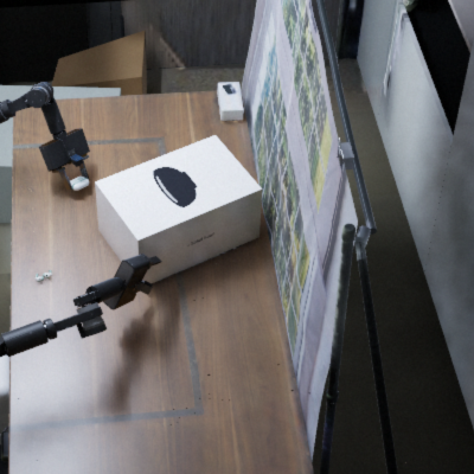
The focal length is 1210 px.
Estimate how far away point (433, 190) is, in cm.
436.6
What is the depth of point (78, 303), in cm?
301.2
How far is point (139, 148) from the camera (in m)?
3.757
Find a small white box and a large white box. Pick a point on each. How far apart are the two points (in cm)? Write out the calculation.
Small white box: pixel (229, 101), depth ≈ 384.3 cm
Large white box: pixel (175, 217), depth ≈ 328.0 cm
Difference across the image ≈ 40.8 cm
Depth difference = 384.3 - 328.0 = 56.3 cm
Straight-line distance = √(difference across the image² + depth difference²) = √(40.8² + 56.3²) = 69.5 cm
